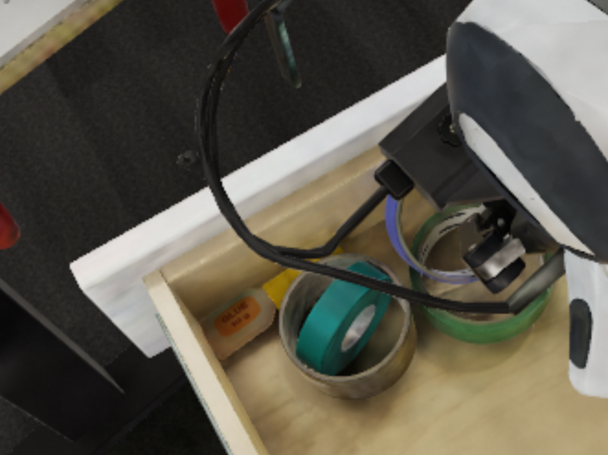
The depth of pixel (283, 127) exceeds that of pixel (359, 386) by 94.2 centimeters.
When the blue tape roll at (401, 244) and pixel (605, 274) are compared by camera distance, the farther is the blue tape roll at (401, 244).
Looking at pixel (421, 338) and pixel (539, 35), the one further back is pixel (421, 338).
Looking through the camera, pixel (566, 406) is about 69.1 centimeters away.
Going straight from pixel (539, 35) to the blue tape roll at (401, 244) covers 33.6 centimeters.
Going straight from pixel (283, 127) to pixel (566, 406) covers 98.5 centimeters.
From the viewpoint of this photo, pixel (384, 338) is 72.5 centimeters away.
